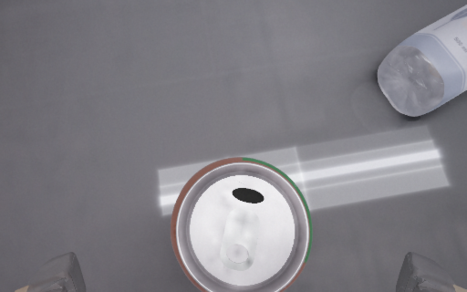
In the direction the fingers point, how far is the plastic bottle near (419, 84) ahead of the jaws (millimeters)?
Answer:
133
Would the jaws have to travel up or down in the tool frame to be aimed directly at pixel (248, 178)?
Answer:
up
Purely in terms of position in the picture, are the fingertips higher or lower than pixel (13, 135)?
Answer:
Lower
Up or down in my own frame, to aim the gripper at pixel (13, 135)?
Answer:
down
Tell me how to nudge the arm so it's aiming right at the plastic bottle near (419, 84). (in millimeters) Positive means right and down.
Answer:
149, -38
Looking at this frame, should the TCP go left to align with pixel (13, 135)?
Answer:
Yes
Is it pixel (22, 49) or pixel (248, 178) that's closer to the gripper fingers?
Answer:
pixel (248, 178)
